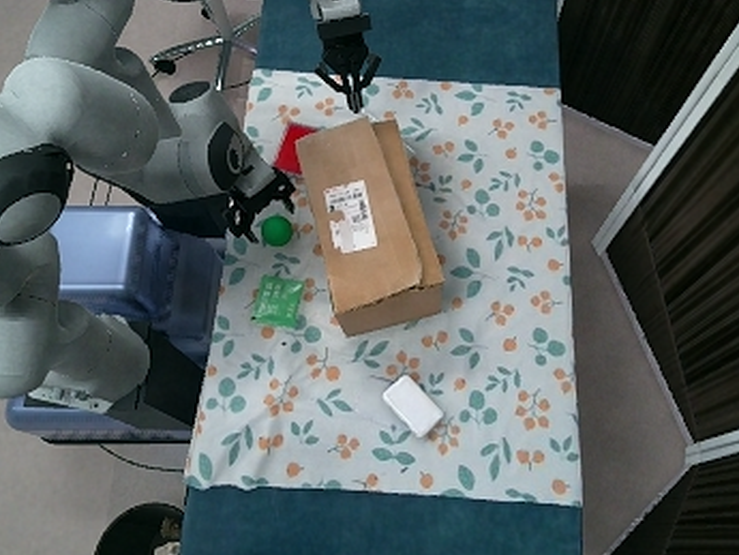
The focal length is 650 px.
Along the viewing direction, how far away is the cardboard box near x=371, y=215 (metres)? Just the number. Answer: 1.16
Quick one: how much further out is the waste bin near x=146, y=551 than the white rounded block near x=410, y=403 (metres)? Just the number. Answer: 0.64
In terms of depth, which comes first from the camera: the green tea packet near x=279, y=296 or point x=686, y=221? Answer: green tea packet near x=279, y=296
what is distance of point x=258, y=178 to the camera
(Unit: metres) Just the number. Answer: 1.12
